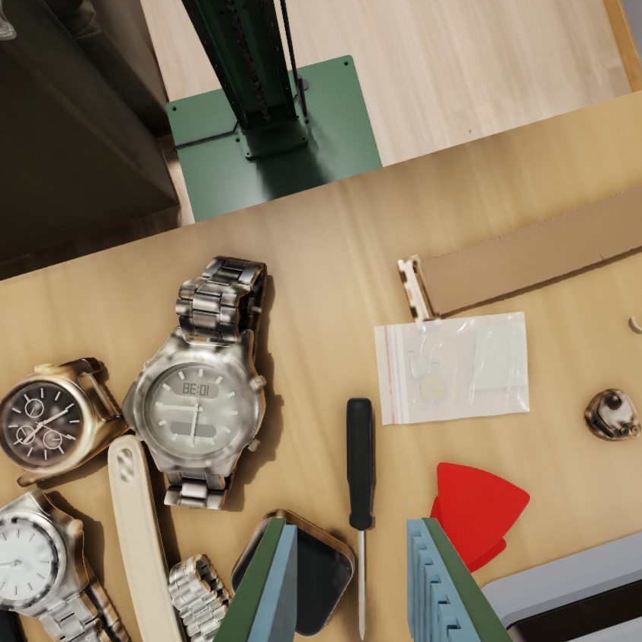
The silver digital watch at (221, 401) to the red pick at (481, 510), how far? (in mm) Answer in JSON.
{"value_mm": 108}
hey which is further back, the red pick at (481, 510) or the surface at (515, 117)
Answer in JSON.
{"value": "surface at (515, 117)"}
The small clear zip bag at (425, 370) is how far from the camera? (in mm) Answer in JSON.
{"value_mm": 103}
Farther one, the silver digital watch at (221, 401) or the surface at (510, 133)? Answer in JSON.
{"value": "surface at (510, 133)"}
